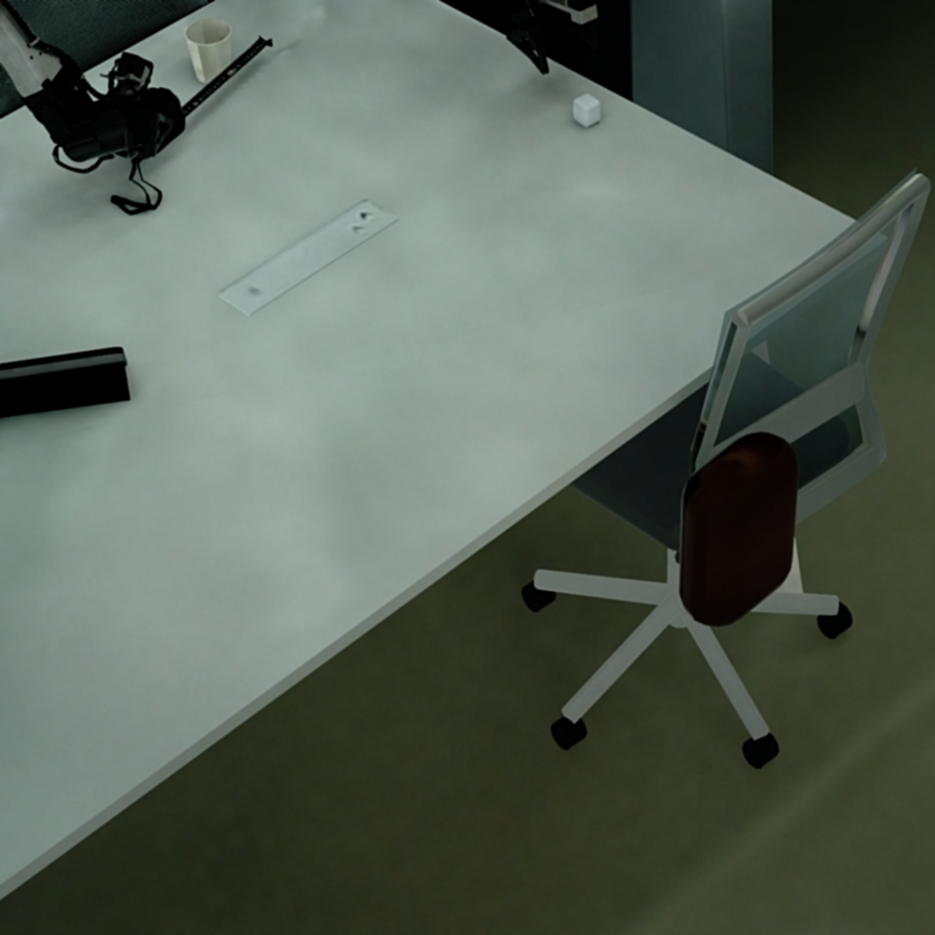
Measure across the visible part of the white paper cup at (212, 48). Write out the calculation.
True span ≈ 6.5 cm
Opposite edges: (190, 55), (230, 43)
Span in pixels = √((230 − 190)² + (55 − 43)²) = 42 px
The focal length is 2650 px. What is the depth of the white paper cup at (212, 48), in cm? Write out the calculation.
Distance from the camera = focal length × true span ÷ span in pixels = 2650 × 6.5 ÷ 42 = 410.1 cm
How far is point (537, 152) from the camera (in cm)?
398.3
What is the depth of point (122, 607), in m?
3.33
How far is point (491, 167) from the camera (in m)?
3.96
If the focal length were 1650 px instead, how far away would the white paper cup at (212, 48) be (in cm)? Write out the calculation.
Distance from the camera = focal length × true span ÷ span in pixels = 1650 × 6.5 ÷ 42 = 255.4 cm
